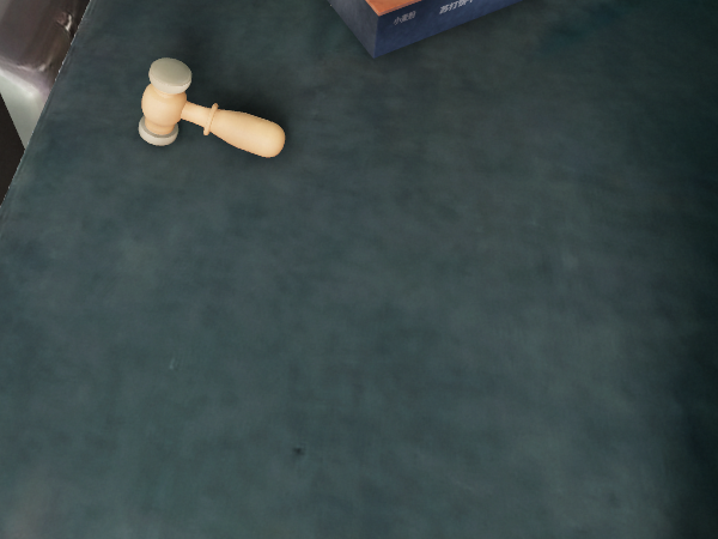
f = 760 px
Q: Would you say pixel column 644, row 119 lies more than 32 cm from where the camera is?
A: yes
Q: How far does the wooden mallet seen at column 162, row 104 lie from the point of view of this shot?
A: 58.8 cm
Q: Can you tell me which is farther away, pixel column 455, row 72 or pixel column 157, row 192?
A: pixel column 455, row 72
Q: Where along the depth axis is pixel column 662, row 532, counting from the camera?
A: 50.9 cm
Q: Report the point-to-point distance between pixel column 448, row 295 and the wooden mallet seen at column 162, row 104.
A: 27.0 cm
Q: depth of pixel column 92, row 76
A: 66.6 cm
